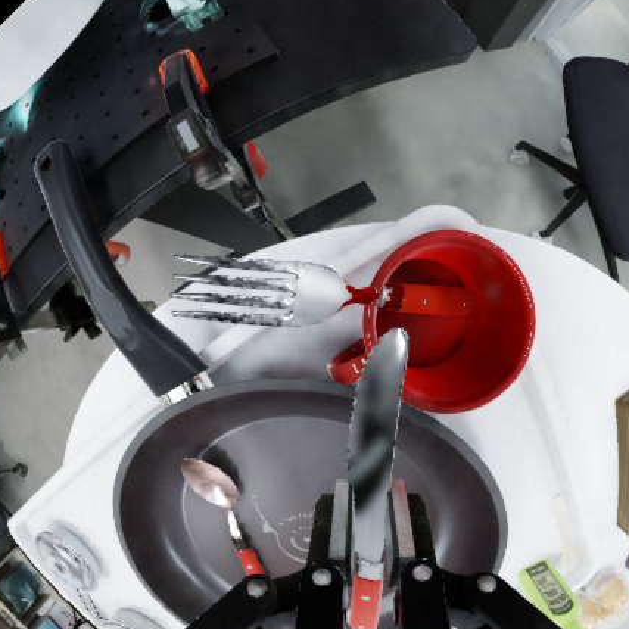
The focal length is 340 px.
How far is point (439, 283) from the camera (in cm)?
22.8
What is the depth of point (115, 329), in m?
0.155
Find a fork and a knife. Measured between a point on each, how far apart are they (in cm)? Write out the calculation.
Fork: at (310, 295), depth ≈ 12.2 cm
Knife: at (369, 447), depth ≈ 10.7 cm
Offset across the image ≈ 5.6 cm
Depth offset = 12.2 - 10.7 = 1.5 cm
Distance = √(offset across the image² + depth offset²) = √(5.6² + 1.5²) = 5.8 cm
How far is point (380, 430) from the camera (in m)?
0.103
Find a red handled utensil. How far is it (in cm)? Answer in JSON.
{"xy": [193, 469], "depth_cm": 22.5}
